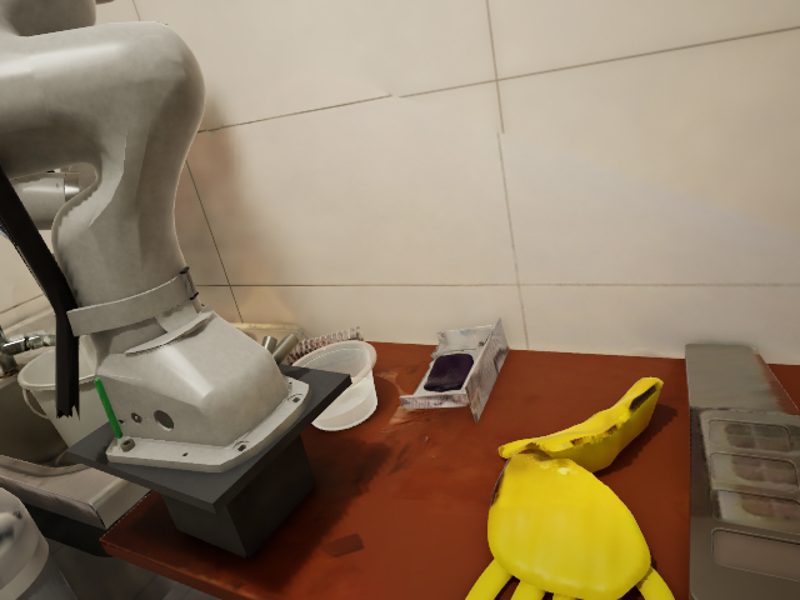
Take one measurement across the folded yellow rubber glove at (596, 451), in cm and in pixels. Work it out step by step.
True size ≈ 5.3 cm
Edges: (582, 422), (604, 468)
Apparent size = √((604 - 582)² + (468 - 422)²) = 51 px
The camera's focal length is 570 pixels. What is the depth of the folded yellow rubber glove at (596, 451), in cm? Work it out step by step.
Depth = focal length × true size / apparent size = 570 × 5.3 / 51 = 59.2 cm
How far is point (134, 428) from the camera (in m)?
0.58
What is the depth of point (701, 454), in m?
0.55
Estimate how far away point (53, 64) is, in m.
0.47
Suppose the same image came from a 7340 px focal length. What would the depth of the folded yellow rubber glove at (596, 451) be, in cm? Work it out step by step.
Depth = focal length × true size / apparent size = 7340 × 5.3 / 51 = 762.8 cm
